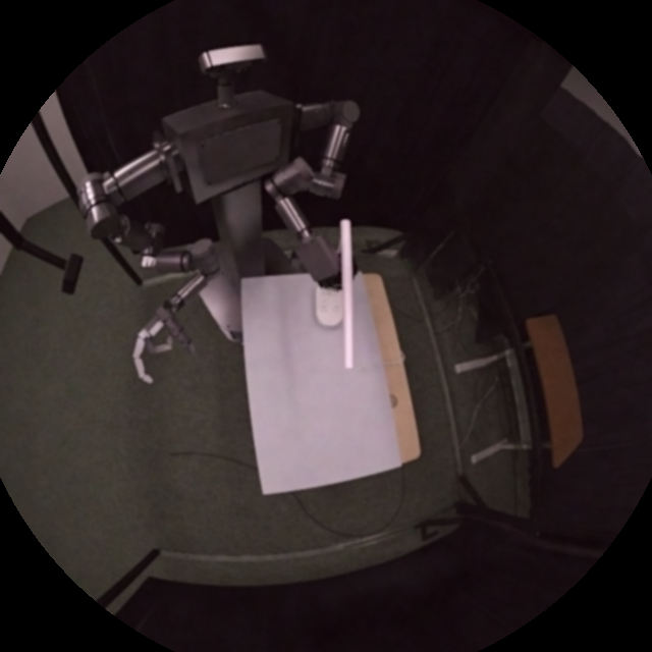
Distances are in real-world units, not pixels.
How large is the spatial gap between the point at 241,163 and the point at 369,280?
703 mm

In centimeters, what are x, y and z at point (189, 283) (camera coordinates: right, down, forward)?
(-38.4, -11.9, 62.1)

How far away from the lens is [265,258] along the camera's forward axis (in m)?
1.299

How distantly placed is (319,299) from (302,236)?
1.158 ft

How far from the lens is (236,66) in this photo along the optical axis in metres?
0.304

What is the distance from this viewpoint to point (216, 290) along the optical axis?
118.1cm

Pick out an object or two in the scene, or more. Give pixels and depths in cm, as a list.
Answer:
- white desk lamp [343,310]: 55.3 cm

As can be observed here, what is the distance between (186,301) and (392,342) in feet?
2.485

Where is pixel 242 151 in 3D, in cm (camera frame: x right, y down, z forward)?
(-21.7, -45.7, 51.0)

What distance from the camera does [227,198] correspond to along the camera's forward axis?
2.092 feet

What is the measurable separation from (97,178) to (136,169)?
0.392ft

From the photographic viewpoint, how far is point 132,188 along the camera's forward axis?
40.1cm

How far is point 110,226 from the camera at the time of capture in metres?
0.398

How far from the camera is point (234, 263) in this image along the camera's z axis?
0.965m

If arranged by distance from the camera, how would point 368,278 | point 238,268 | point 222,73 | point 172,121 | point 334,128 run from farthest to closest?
point 368,278
point 238,268
point 334,128
point 172,121
point 222,73

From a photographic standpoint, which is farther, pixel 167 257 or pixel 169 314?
pixel 167 257

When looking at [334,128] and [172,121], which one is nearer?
[172,121]

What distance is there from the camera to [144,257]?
0.628 m
